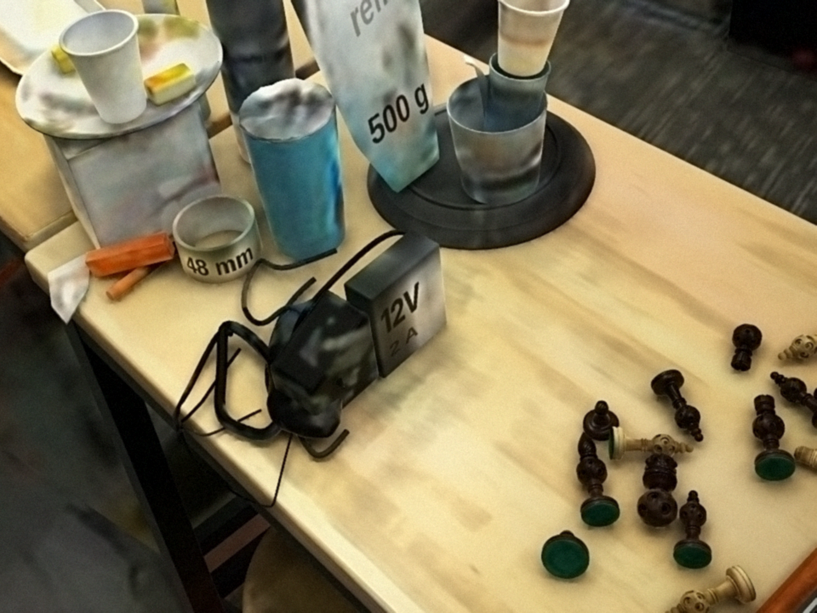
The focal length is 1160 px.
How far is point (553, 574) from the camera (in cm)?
94.2
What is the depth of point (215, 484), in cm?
226.8
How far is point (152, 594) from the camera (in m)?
2.12
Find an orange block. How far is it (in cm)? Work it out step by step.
Location: (126, 256)
Edge pixels: (51, 303), (163, 232)
Apparent size = √((163 - 51)² + (303 - 232)²) = 133 px
Real size ≈ 14.5 cm
Depth = focal length × real size / apparent size = 1160 × 14.5 / 133 = 126.5 cm
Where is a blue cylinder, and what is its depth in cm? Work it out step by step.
Location: (293, 144)
Edge pixels: (256, 180), (339, 156)
Apparent size = √((339 - 256)² + (180 - 156)²) = 86 px
Real size ≈ 8.9 cm
Depth = focal length × real size / apparent size = 1160 × 8.9 / 86 = 120.0 cm
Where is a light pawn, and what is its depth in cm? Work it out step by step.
Location: (625, 445)
Edge pixels: (608, 443), (684, 443)
Apparent size = 684 - 608 = 76 px
Real size ≈ 6.2 cm
Depth = focal length × real size / apparent size = 1160 × 6.2 / 76 = 94.6 cm
